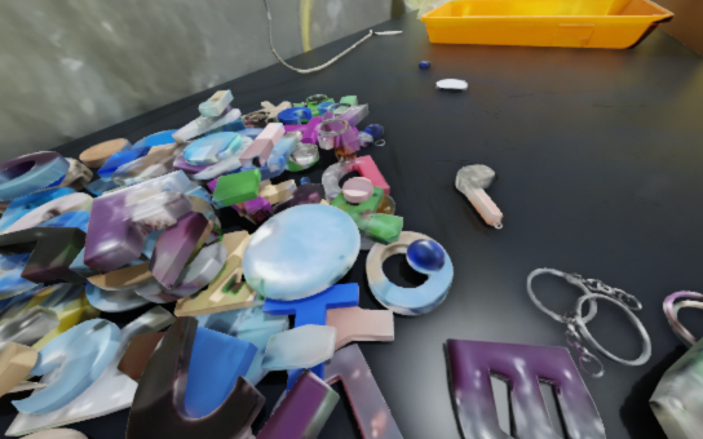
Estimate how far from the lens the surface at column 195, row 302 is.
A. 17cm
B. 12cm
B.
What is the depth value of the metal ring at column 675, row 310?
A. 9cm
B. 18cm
A.
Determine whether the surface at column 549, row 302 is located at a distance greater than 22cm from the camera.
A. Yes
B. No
B.
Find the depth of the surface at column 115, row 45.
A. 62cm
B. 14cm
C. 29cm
C.
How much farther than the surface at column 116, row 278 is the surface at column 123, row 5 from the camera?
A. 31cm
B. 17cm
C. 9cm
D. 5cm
B.
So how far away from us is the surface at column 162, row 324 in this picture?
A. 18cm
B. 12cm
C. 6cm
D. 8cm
B.
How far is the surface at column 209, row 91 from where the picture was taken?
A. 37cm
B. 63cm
A.
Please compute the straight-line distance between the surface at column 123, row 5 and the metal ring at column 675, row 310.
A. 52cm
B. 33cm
A.
